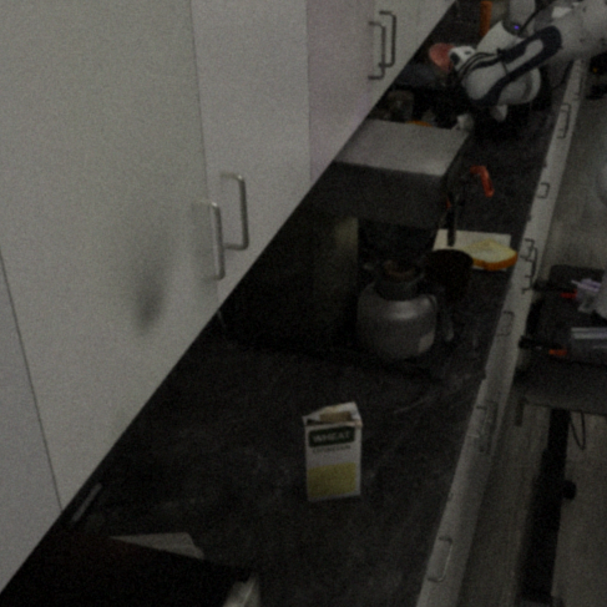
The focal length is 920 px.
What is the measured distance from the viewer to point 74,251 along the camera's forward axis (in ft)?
2.82

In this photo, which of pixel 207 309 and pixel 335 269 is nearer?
pixel 207 309

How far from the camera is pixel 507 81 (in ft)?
6.44

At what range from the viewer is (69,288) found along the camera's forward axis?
2.819 feet

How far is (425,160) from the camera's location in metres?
1.65

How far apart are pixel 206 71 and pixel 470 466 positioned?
127.3cm

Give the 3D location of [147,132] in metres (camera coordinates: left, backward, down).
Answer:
(0.162, -0.964, -0.178)

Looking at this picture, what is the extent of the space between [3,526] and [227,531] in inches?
28.43

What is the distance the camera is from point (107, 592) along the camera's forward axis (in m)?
0.96

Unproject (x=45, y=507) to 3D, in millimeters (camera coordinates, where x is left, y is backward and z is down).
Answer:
(247, -873, 196)

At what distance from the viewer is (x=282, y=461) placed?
1637mm

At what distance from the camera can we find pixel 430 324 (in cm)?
186.5

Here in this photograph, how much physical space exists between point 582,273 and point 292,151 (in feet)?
4.08

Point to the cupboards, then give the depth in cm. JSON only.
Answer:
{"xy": [347, 87], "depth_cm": 165.9}

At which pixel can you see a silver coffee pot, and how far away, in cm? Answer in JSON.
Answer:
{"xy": [413, 308], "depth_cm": 183.4}

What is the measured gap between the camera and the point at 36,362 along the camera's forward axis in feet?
2.70

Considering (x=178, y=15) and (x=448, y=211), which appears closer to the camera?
(x=178, y=15)

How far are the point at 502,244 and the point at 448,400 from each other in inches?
23.76

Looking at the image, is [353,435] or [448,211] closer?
[353,435]
